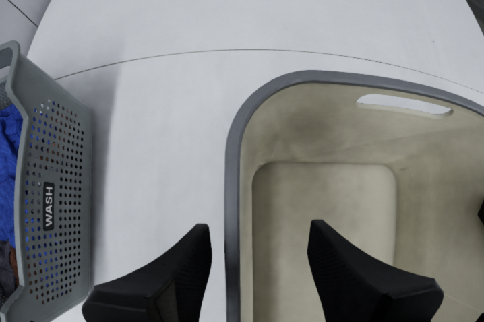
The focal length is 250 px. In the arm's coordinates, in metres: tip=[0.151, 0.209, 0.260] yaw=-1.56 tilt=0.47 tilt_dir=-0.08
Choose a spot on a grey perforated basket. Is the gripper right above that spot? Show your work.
Grey perforated basket: pixel (35, 88)
Where the gripper would land: (251, 217)
Error right in the picture ≈ -0.244 m
Error up in the picture ≈ 0.151 m
Picture right, in the arm's axes = (cos(yaw), sin(yaw)) = (cos(-1.56), sin(-1.56)) = (0.011, -1.000)
Picture up, in the arm's axes = (-sin(yaw), cos(yaw)) = (1.000, 0.011)
Move = error right × picture right + error up × picture up = -0.244 × (0.011, -1.000) + 0.151 × (1.000, 0.011) = (0.148, 0.246) m
New position = tip + move = (0.151, 0.209) + (0.148, 0.246) = (0.299, 0.455) m
Length of the move = √(0.148² + 0.246²) = 0.287 m
Lined up (within 0.02 m)? 0.287 ≥ 0.02, so no
